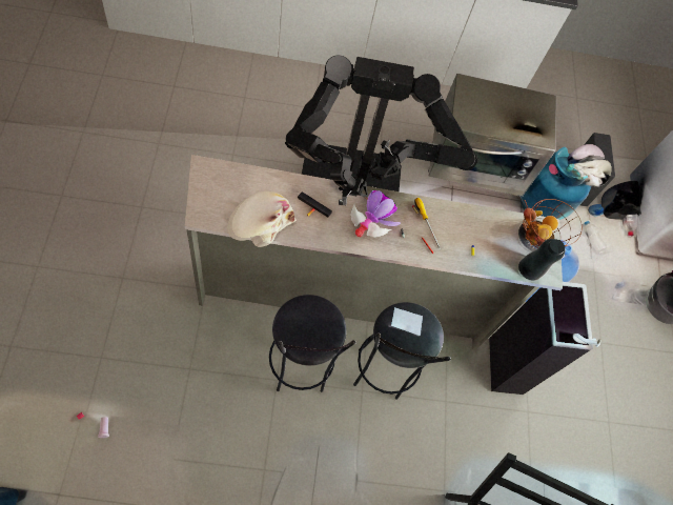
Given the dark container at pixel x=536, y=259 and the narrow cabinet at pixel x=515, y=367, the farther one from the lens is the narrow cabinet.
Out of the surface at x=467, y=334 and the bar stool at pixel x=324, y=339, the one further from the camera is the surface at x=467, y=334.
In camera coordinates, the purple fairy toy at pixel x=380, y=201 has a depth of 2.85 meters.
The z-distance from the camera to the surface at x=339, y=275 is 3.32 meters.
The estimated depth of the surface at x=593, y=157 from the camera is 4.02 meters.
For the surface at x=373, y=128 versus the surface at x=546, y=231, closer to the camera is the surface at x=546, y=231.
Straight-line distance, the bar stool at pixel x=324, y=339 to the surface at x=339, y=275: 0.45 meters.
